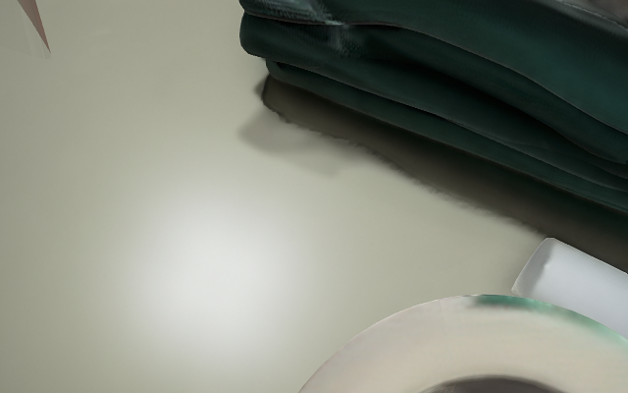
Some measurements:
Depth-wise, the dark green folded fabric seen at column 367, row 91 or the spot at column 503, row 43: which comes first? the spot at column 503, row 43
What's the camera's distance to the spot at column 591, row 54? about 10 in
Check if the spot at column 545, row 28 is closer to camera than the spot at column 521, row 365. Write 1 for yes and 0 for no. 0
